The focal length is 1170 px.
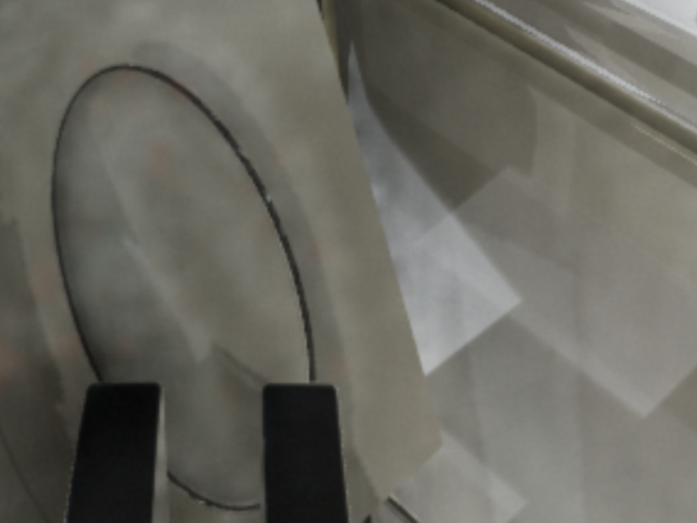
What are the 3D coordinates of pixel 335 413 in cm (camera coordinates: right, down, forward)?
(-0.1, 1.4, 10.6)

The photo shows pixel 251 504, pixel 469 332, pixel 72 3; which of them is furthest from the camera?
pixel 469 332

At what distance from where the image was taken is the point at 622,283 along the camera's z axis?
148mm

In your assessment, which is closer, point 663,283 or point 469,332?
point 663,283

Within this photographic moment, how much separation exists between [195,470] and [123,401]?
3.4cm

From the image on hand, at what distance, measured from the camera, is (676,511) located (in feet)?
0.57

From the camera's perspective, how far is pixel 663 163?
0.423ft

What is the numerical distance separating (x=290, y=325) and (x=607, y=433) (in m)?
0.06

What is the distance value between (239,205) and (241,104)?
0.01 m

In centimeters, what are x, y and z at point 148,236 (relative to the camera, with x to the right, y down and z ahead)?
(-2.0, -0.2, 11.8)

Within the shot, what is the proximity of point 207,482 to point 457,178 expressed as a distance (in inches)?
2.12

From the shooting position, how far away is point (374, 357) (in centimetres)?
15.2

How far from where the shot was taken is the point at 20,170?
105 mm

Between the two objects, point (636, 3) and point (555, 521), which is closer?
point (636, 3)

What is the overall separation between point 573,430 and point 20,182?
0.341 feet

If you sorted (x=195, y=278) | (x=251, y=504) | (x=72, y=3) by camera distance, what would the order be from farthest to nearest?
(x=251, y=504)
(x=195, y=278)
(x=72, y=3)

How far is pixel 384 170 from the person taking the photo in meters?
0.18

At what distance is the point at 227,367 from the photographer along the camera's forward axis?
133 mm

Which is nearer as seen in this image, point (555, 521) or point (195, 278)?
point (195, 278)

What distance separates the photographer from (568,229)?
5.89 inches

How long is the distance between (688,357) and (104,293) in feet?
0.24

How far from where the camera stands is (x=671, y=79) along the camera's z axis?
0.12 metres

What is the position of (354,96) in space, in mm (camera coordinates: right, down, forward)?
(1, -24, 169)
